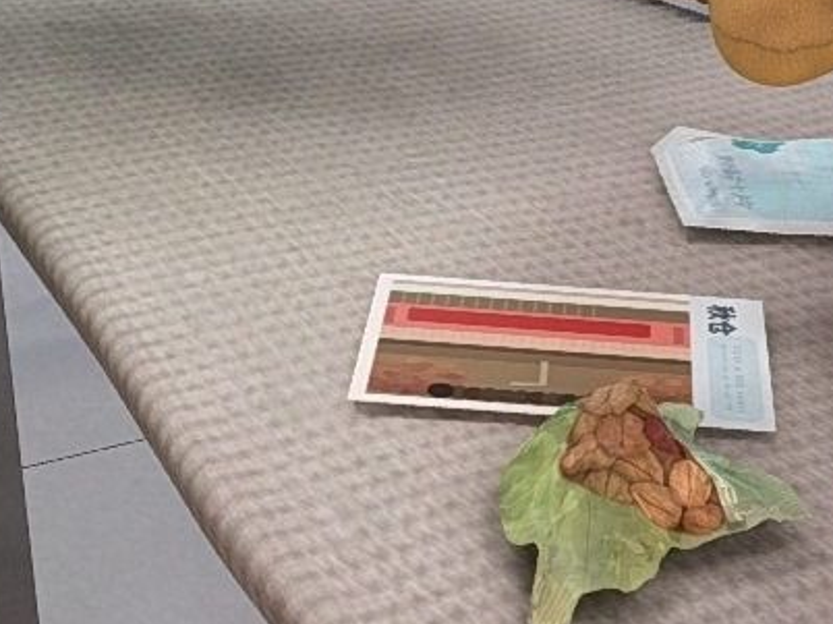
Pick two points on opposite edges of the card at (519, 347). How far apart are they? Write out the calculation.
True span ≈ 14.0 cm
Endpoints: (362, 336), (768, 366)
Apparent span = √((768 - 362)² + (366 - 336)²) = 407 px
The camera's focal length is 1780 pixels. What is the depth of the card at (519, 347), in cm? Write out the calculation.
Distance from the camera = focal length × true span / apparent span = 1780 × 14.0 / 407 = 61.2 cm
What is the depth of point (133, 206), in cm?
71.5
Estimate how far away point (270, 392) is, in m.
0.59
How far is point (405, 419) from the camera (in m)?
0.58
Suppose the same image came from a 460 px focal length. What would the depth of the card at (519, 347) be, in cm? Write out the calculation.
Distance from the camera = focal length × true span / apparent span = 460 × 14.0 / 407 = 15.8 cm
